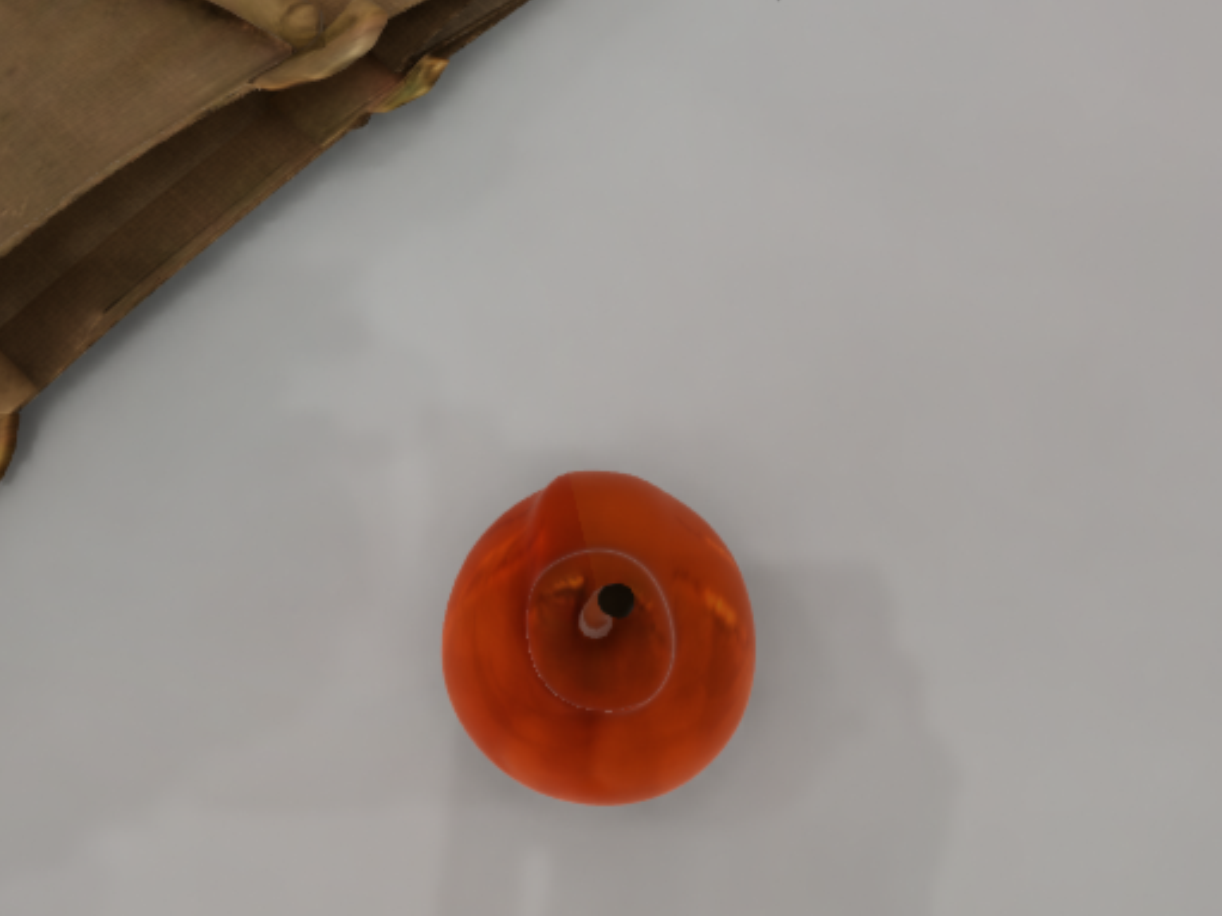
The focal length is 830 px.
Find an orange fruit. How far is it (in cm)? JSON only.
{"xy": [567, 596], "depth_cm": 17.2}
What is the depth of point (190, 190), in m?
0.280
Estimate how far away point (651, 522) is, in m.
0.202
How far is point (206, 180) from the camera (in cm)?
28.1
